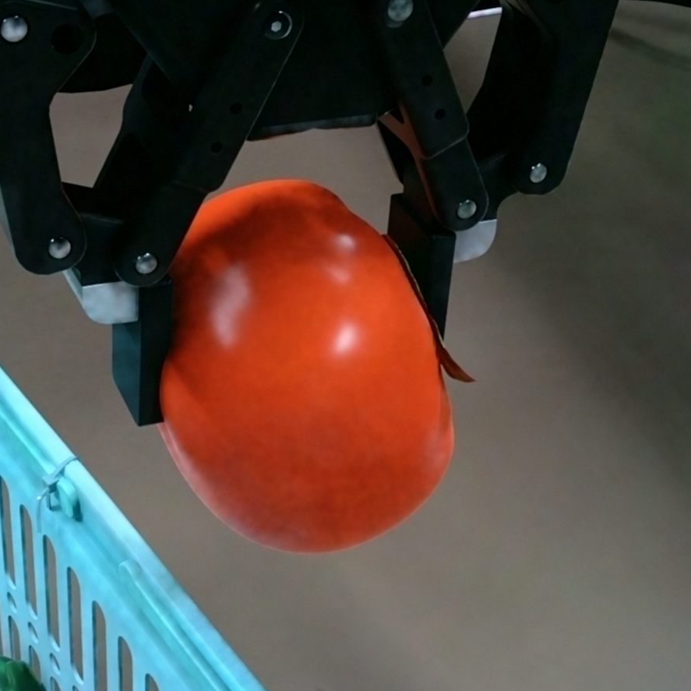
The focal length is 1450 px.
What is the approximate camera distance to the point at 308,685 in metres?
0.57

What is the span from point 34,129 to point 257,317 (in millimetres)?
64

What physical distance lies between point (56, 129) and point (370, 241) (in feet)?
2.11

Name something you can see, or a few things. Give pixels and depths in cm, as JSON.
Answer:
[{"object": "blue shopping basket", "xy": [212, 669], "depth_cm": 38.2}, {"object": "tomato", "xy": [294, 434], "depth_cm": 31.0}]

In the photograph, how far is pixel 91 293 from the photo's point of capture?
11.99 inches

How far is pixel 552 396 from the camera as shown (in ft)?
2.35

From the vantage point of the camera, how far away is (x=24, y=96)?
0.880ft

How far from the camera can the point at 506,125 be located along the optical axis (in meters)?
0.34

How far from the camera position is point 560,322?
767mm

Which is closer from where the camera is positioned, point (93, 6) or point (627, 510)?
point (93, 6)

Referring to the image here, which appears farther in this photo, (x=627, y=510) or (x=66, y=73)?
(x=627, y=510)

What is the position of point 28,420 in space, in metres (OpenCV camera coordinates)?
(-0.100, 0.024, 0.457)

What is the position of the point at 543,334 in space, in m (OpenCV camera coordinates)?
(0.103, -0.006, 0.758)

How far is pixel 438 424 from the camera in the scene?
328 millimetres

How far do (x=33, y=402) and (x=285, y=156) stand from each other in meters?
0.27

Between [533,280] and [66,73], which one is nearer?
[66,73]

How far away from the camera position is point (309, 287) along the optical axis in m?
0.31

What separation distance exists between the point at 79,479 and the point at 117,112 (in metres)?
0.55
